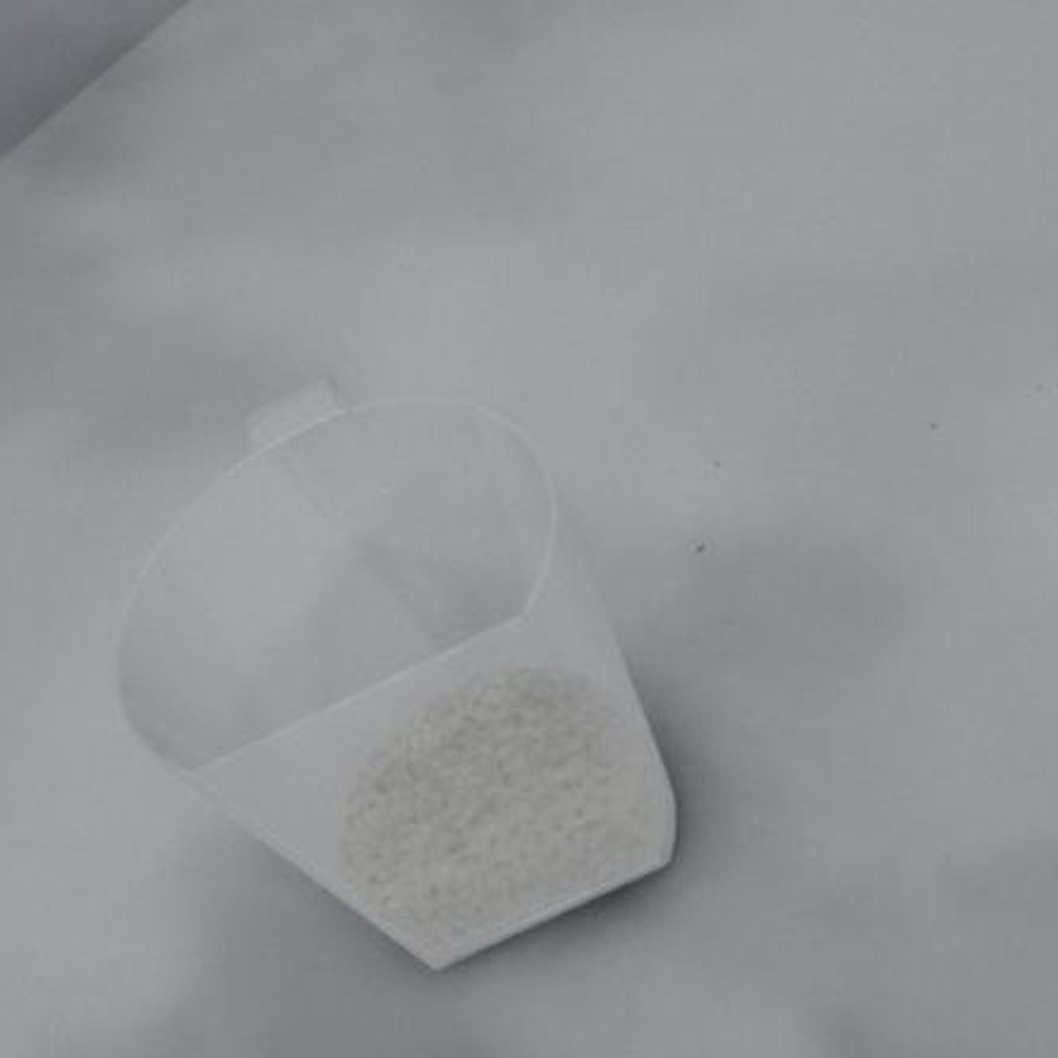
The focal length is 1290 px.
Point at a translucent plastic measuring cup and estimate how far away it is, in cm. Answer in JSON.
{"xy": [499, 748], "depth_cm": 18.7}
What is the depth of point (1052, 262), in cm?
28.8
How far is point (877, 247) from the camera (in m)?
0.31
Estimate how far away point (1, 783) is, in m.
0.31
